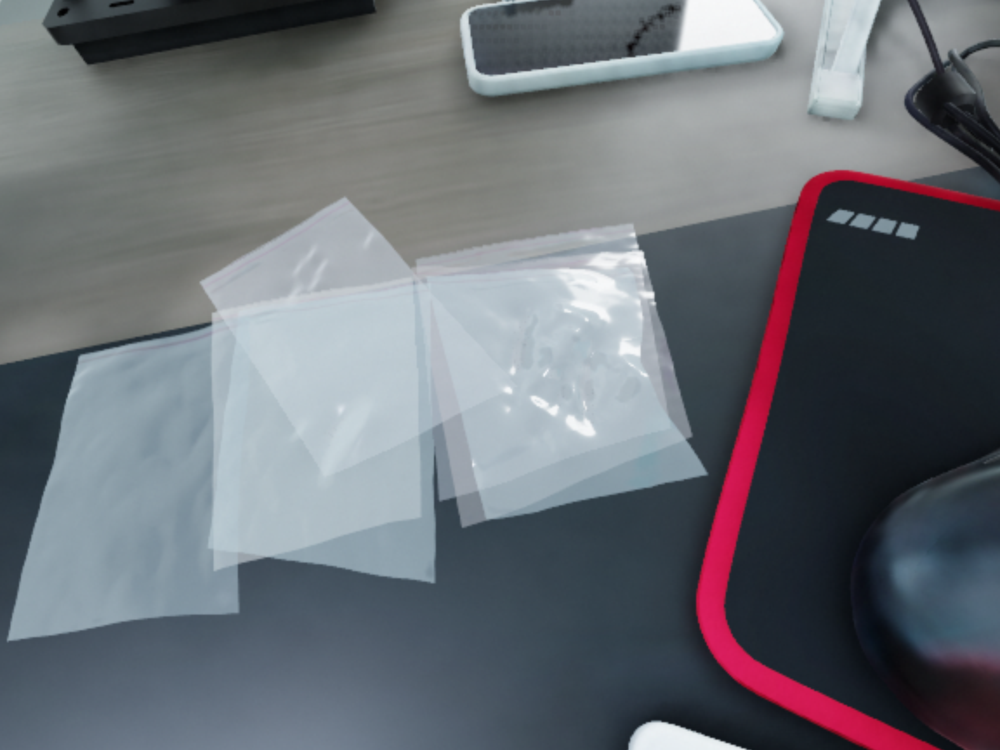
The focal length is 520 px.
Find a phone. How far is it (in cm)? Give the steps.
Pixel: (535, 35)
Edges: (463, 53), (770, 12)
Apparent size = sqrt((770 - 463)^2 + (53 - 12)^2) = 310 px
Actual size ≈ 16.3 cm
Distance = focal length * actual size / apparent size = 520 * 16.3 / 310 = 27.3 cm
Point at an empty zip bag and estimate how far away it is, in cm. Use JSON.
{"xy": [337, 361], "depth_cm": 18.2}
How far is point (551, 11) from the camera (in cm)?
29.3
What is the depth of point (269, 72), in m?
0.302
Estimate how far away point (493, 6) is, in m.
0.300
